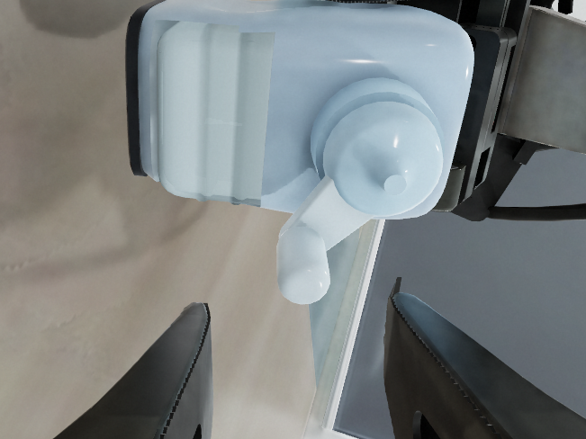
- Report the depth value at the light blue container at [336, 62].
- About 0.113 meters
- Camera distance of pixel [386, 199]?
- About 0.108 meters
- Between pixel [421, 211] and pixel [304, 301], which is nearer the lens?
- Pixel [304, 301]
